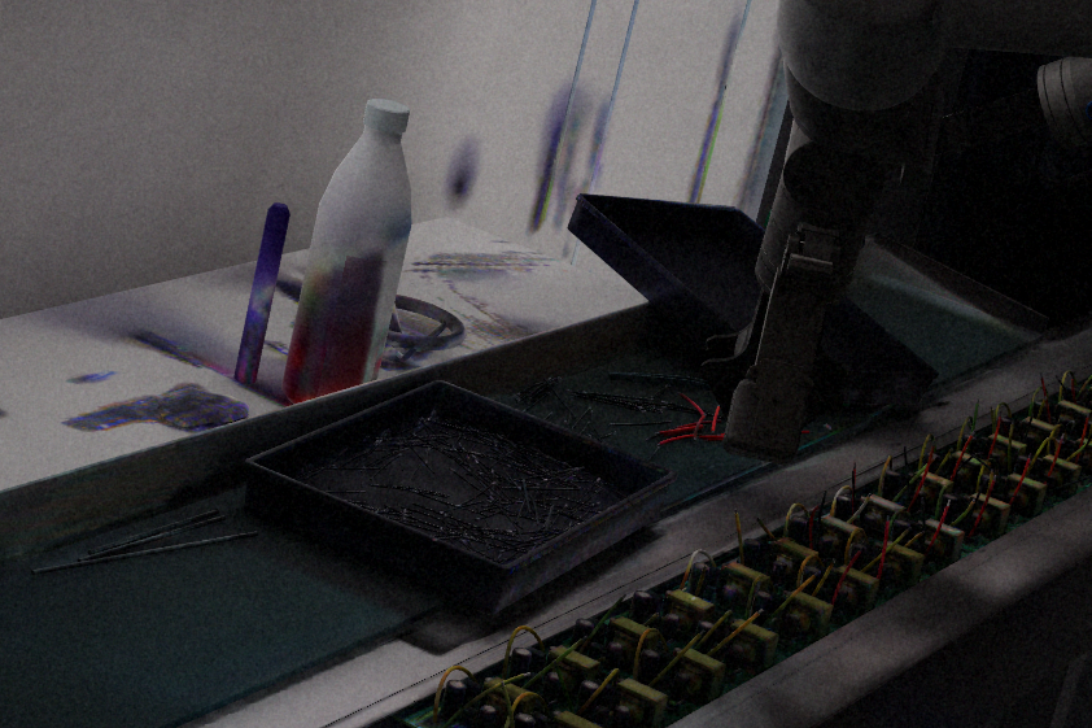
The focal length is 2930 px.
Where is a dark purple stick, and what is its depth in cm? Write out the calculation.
Position in the image: (275, 225)
Opposite edges: (243, 382), (280, 204)
Size in pixels = sqrt((280 - 243)^2 + (382 - 204)^2) = 182 px
Physical size ≈ 13.1 cm
Distance from the camera = focal length * physical size / size in pixels = 2930 * 13.1 / 182 = 210.9 cm
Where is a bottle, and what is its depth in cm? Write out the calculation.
Position in the image: (353, 284)
Opposite edges: (310, 245), (403, 264)
Size in pixels = sqrt((403 - 310)^2 + (264 - 245)^2) = 95 px
Physical size ≈ 6.5 cm
Distance from the camera = focal length * physical size / size in pixels = 2930 * 6.5 / 95 = 200.5 cm
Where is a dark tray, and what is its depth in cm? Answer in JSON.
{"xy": [650, 482], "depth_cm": 174.8}
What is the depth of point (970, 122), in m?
1.920
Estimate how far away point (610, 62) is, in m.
2.722
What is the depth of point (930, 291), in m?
2.362
